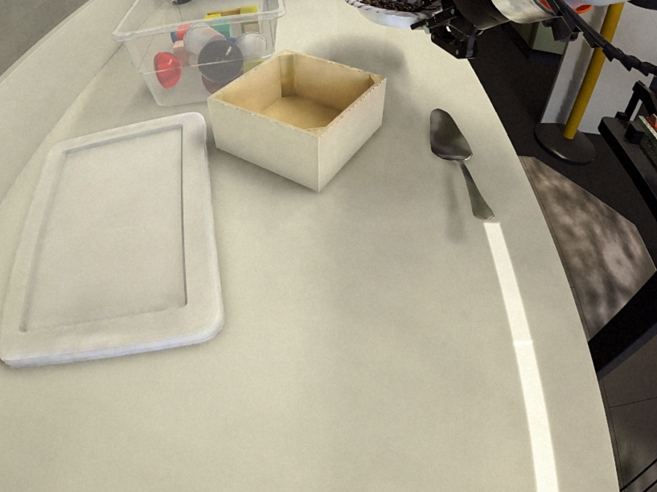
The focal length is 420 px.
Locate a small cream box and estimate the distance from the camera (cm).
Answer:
(300, 100), 47.9 cm

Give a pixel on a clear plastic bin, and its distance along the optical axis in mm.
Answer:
(210, 57), 428 mm

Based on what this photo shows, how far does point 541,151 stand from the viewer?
1.831 m

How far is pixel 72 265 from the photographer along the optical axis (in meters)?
0.317

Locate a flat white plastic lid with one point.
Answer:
(115, 206)

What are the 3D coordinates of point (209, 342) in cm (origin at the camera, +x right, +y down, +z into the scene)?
(-8.6, 7.0, 29.0)

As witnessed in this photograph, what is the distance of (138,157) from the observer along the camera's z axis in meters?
0.406

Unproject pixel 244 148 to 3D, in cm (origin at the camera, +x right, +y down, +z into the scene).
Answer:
(-8.3, -9.7, 40.2)

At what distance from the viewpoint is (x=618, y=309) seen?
127.9cm

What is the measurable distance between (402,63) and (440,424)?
0.489 m

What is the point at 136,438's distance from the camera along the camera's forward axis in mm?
241

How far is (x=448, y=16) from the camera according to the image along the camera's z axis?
0.395m

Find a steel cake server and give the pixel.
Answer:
(443, 142)

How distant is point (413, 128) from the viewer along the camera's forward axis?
0.455 meters

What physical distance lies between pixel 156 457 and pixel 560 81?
7.074 feet

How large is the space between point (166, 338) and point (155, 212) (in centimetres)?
13.2

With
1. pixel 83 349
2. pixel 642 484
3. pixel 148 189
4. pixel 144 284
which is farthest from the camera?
pixel 642 484

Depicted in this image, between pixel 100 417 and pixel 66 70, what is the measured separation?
481 mm

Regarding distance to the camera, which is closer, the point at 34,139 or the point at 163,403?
the point at 163,403

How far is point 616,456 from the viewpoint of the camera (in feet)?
3.129

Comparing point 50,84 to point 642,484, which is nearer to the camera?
point 50,84
